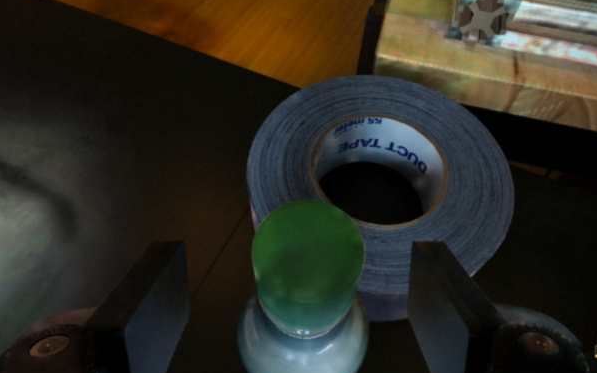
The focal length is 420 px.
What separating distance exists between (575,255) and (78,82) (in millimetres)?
389

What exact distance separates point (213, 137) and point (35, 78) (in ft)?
0.536

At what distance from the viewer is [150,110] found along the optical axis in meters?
0.331

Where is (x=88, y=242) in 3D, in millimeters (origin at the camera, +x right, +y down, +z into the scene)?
(-134, 36, 270)

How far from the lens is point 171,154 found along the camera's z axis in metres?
0.308

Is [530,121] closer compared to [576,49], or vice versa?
[576,49]

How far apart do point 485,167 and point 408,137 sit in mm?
50

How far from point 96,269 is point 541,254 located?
282 mm

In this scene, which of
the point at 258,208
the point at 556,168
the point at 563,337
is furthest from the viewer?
the point at 556,168

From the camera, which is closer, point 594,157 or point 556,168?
point 594,157

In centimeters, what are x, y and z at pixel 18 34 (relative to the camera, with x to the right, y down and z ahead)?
(-24.9, -13.5, 37.7)

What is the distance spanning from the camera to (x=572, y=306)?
0.827 ft

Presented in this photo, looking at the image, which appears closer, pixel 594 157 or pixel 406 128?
pixel 406 128

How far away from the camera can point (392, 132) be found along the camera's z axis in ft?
0.902

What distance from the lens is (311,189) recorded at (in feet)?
0.779

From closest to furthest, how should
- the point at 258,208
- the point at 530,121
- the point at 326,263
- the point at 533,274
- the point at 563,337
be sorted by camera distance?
the point at 563,337 < the point at 326,263 < the point at 258,208 < the point at 533,274 < the point at 530,121

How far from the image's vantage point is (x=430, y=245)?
0.099 meters

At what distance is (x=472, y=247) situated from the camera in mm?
219

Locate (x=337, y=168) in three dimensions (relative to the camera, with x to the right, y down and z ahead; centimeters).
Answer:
(2.8, -1.3, 30.4)

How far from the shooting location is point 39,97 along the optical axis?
0.337 m

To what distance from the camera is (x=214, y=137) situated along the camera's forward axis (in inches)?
12.50

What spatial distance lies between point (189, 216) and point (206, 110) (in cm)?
9.5

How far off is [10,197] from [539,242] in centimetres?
35.5
